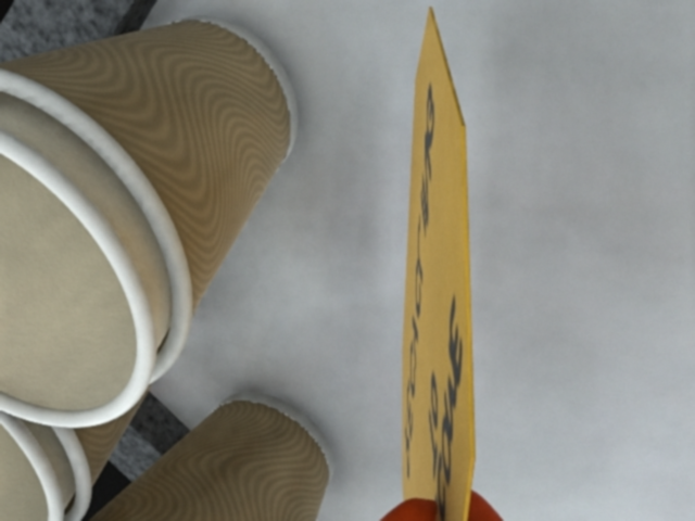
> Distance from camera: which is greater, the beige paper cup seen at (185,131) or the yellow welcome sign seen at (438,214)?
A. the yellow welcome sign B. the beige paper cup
B. the beige paper cup
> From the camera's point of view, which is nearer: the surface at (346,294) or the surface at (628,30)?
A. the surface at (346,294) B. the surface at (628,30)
B. the surface at (628,30)
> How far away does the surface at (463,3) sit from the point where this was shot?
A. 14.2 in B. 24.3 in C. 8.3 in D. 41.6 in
C. 8.3 in
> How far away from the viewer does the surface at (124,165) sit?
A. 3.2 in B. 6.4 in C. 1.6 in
B. 6.4 in
